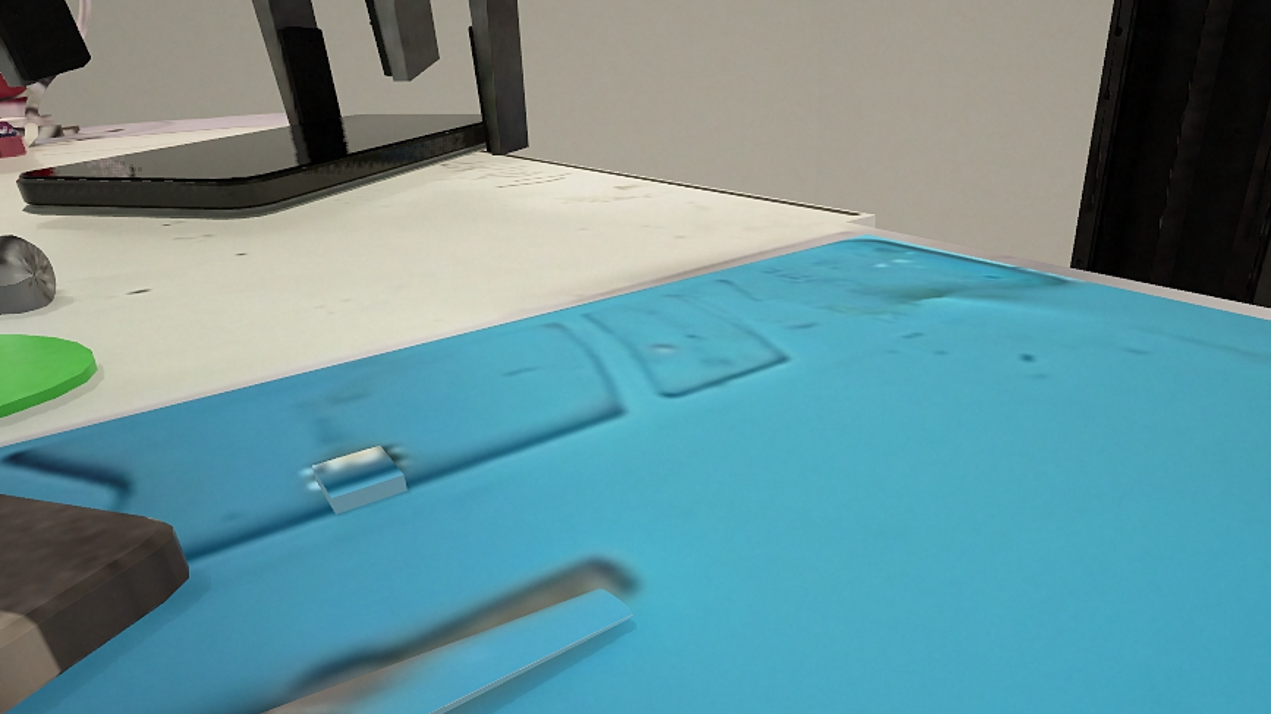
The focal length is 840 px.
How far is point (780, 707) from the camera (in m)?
0.062
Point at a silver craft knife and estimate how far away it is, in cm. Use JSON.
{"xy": [392, 701], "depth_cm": 5.8}
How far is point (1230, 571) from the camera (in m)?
0.076
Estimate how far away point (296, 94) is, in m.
0.332
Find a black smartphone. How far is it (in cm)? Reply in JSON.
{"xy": [296, 159], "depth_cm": 24.3}
